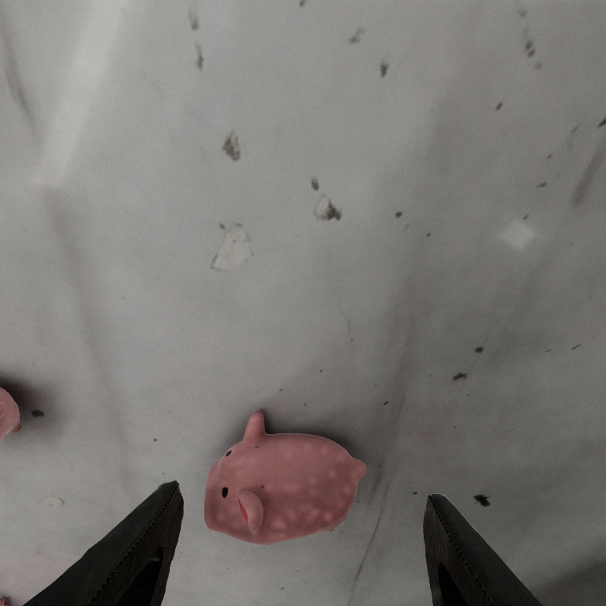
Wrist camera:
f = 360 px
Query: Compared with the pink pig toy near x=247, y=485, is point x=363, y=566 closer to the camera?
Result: No
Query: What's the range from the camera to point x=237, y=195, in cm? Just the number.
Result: 8.0
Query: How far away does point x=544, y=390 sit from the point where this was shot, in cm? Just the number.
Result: 10.5
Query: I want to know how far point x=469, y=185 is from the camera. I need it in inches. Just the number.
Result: 3.0
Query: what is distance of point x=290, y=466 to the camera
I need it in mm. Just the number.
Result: 102
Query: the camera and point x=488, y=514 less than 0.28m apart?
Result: Yes
